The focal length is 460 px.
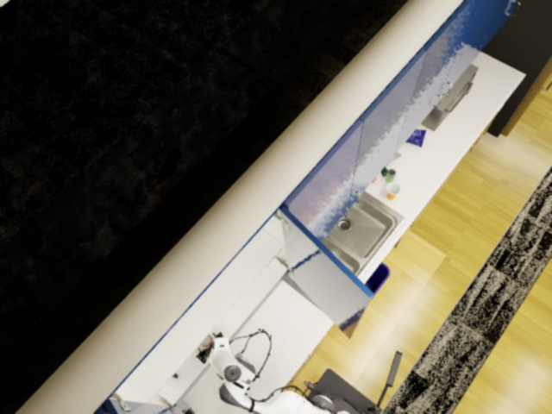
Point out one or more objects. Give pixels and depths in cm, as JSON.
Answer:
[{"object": "cabinet door", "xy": [313, 272], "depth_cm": 189.2}]

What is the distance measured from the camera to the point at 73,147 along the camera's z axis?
1.324m

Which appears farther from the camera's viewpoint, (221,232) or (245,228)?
(245,228)

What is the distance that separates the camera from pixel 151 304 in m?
1.270

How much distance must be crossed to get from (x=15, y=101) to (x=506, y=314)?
1476 millimetres

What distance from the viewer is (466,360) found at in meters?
1.018

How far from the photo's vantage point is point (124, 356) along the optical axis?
1.335 meters

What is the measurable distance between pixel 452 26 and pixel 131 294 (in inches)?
67.51

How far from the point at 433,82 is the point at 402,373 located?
7.221ft

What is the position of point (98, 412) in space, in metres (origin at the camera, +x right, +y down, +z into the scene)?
(-0.534, 0.620, 1.399)

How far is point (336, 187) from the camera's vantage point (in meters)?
2.036

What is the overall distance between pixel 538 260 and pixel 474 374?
1.033ft

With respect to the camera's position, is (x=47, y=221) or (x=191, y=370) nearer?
(x=47, y=221)

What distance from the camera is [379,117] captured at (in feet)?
6.282

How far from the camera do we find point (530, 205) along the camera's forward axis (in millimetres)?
1174

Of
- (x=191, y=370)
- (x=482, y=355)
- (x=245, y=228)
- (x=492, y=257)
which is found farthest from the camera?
(x=191, y=370)

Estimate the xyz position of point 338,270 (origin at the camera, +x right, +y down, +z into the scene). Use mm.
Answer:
(211, 213, 1563)

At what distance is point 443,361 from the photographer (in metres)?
1.020
